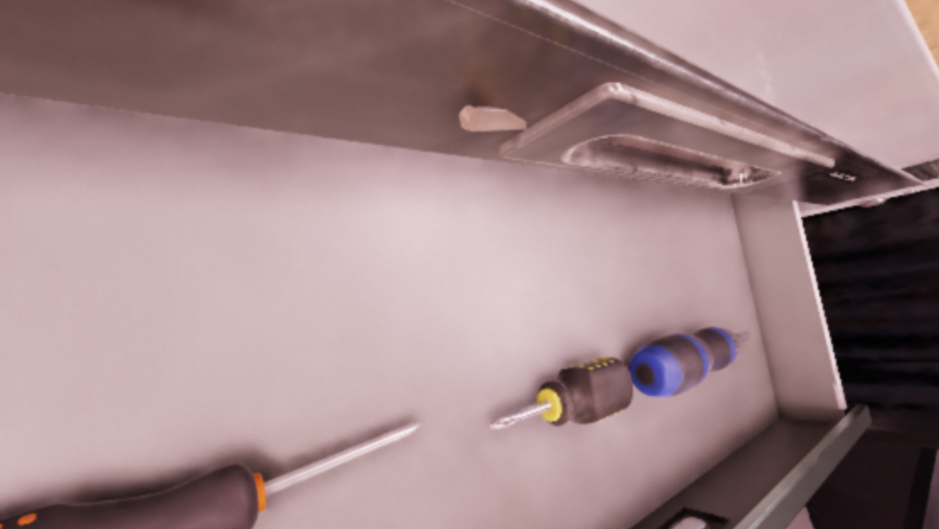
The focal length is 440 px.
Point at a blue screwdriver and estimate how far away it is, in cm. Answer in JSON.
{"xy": [719, 349], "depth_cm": 33.1}
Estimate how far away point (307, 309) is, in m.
0.182
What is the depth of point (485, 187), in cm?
25.8
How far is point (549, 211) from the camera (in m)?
0.289
